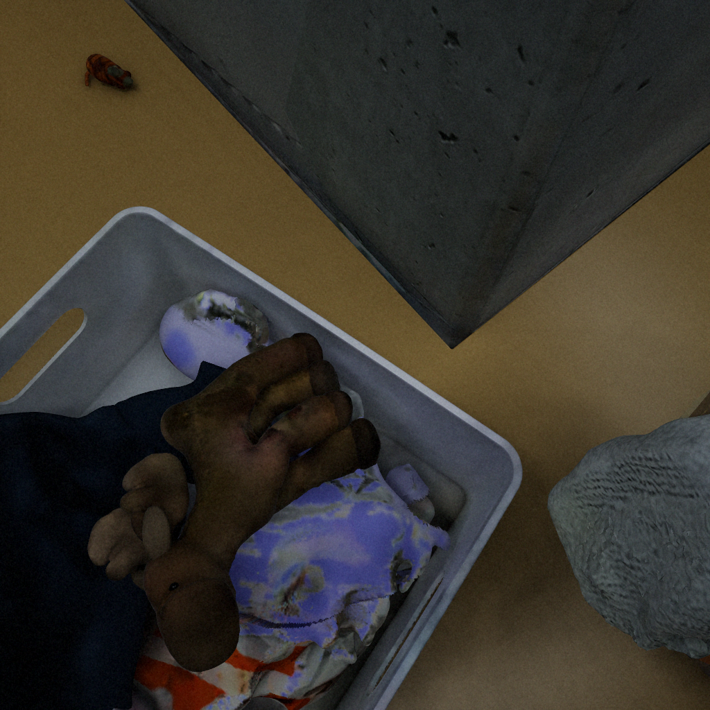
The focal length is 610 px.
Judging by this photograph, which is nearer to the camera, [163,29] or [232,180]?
[232,180]

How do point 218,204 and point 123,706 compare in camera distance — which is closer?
point 123,706

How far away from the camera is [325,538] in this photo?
43.8cm

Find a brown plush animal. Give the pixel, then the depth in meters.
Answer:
[240, 466], 0.384 meters

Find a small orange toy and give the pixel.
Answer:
(108, 73)

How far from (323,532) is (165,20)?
67.0cm

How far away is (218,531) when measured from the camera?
0.368 m

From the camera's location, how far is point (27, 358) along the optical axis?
2.074 ft

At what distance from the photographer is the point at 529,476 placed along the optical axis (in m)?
0.596

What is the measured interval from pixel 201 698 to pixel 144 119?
0.635 metres

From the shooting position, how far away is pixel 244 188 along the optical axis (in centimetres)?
71.2

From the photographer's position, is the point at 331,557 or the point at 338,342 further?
the point at 338,342

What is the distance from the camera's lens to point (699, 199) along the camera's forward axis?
71.7cm

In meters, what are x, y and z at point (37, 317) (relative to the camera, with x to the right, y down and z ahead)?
(-0.250, -0.029, 0.483)

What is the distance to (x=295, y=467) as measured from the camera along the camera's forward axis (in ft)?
1.356

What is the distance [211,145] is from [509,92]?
0.463 metres

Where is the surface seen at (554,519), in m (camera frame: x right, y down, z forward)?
(0.124, 0.102, 0.381)

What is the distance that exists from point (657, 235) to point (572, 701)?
49.3 cm

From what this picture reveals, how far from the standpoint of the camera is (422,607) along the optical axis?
0.463m
